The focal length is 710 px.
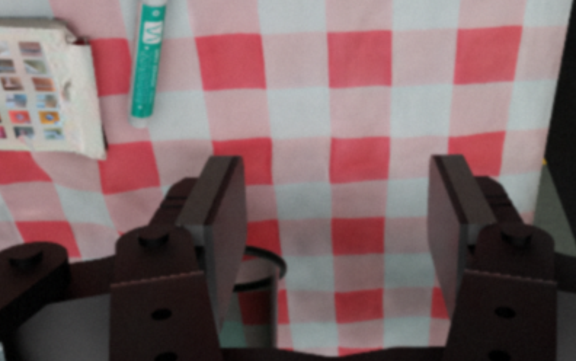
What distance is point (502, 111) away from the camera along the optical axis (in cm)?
46.9

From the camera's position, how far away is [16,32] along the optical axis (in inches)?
16.96

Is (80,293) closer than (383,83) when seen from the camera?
Yes

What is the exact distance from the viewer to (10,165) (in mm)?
515

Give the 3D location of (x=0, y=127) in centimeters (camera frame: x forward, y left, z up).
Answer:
(48.0, 18.6, 3.5)

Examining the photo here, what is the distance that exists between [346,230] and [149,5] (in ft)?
0.77

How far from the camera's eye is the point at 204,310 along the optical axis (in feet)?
0.29

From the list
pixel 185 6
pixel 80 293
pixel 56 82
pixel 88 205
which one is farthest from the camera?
pixel 88 205

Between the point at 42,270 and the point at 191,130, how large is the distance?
0.39 metres

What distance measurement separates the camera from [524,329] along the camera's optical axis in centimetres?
8.2

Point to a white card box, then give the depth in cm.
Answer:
[9,69], 44.9 cm

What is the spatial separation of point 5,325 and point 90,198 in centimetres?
43.6

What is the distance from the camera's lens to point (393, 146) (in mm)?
486

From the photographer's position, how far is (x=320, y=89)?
0.46 m

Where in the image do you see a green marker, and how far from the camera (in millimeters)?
[149,67], 440 millimeters

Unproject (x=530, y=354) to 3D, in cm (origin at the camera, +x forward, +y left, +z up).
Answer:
(7.8, -2.7, -1.9)

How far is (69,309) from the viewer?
0.11 metres

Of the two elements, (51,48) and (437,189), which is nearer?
(437,189)

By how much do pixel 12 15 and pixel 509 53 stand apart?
30.4 cm
